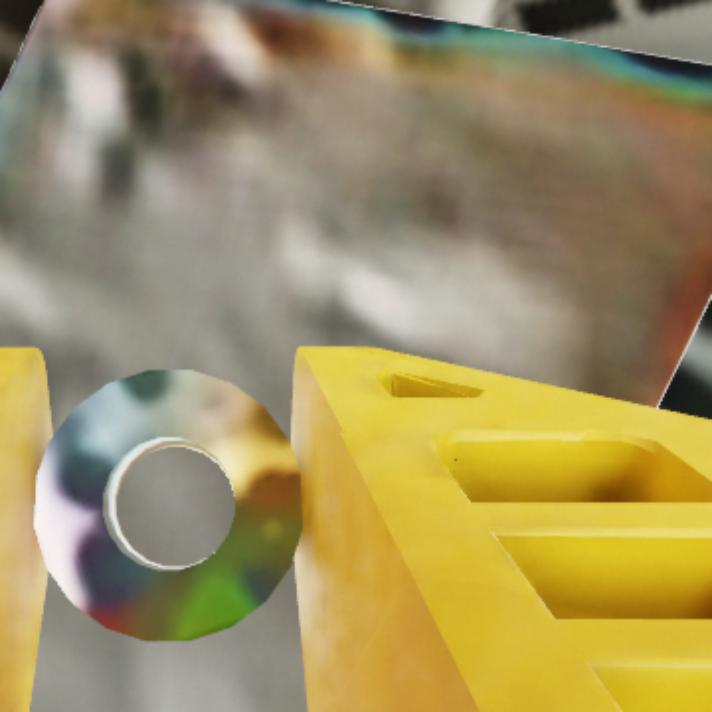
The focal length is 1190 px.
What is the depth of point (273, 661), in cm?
10.5
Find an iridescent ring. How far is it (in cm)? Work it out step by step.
Pixel: (115, 445)
Opposite edges: (168, 370), (168, 640)
Size in the image = 640 - 370 = 270 px
Physical size: about 1.8 cm
Depth = focal length * physical size / size in the image = 1190 * 1.8 / 270 = 7.9 cm
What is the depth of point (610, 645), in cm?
3.7
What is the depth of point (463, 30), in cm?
11.4
